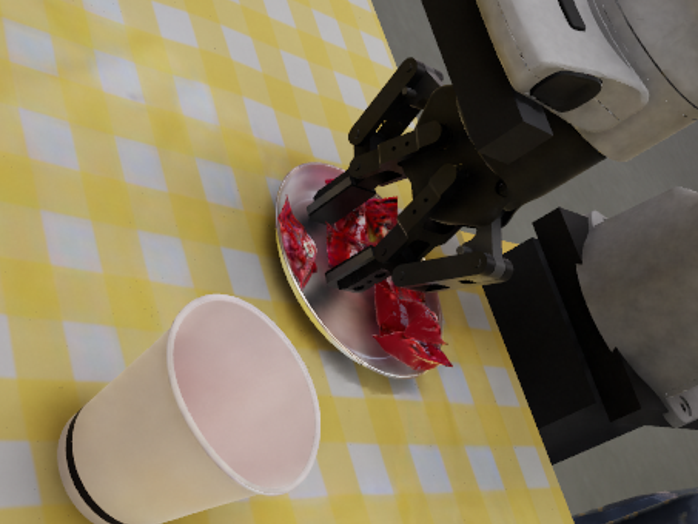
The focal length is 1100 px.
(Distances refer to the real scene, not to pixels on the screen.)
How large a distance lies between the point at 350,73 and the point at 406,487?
1.025ft

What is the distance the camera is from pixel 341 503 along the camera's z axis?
0.542 m

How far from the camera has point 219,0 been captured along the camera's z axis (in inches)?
26.87

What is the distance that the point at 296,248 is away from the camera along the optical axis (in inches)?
23.21

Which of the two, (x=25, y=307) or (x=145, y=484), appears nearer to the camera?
(x=145, y=484)

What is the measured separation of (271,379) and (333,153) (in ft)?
0.940

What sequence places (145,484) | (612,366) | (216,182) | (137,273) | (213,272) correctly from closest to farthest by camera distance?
(145,484), (137,273), (213,272), (216,182), (612,366)

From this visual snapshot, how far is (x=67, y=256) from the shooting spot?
48.1 centimetres

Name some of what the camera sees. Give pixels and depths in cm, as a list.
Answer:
- white paper cup (230, 372): 44.3 cm
- red wrapped candy (421, 321): 62.9 cm

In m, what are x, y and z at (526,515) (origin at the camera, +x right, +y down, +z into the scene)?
(0.106, 0.152, 0.665)

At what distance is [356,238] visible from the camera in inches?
25.92

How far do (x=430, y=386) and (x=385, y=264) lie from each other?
0.099 m

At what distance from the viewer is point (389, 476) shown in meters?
0.581

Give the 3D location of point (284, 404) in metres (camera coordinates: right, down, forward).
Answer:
(-0.026, 0.056, 0.434)

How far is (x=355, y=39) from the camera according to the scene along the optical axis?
800 millimetres

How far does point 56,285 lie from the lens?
468 mm

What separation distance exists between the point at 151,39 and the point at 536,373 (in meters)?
0.411

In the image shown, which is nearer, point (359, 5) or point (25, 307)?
point (25, 307)
